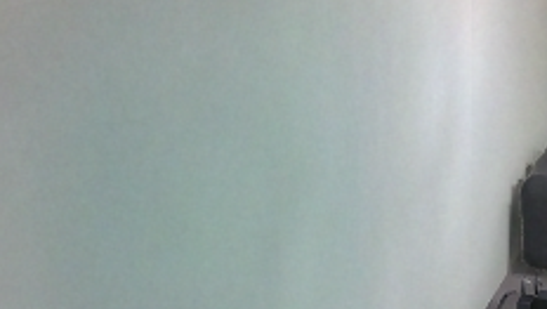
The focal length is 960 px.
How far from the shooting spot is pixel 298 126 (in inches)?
37.17

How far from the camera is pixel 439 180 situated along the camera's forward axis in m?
1.376

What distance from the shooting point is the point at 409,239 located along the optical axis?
128.0 cm

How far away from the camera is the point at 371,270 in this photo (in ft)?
3.816

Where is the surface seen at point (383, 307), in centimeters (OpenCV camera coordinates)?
(13.7, 19.3, 121.4)

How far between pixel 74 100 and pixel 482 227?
1.102 metres

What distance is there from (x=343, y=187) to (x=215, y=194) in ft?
0.917

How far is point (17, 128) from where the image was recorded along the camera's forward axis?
0.583 m

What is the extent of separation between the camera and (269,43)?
87.6 cm

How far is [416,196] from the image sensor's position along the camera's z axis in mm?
1289

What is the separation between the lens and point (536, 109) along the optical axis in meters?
1.888

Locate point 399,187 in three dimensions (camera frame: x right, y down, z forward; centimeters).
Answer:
(15.8, 4.2, 122.7)

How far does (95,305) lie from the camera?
66.8 cm

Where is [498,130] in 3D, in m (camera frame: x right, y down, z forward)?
(0.373, -0.038, 1.646)

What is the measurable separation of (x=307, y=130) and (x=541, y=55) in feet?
3.401
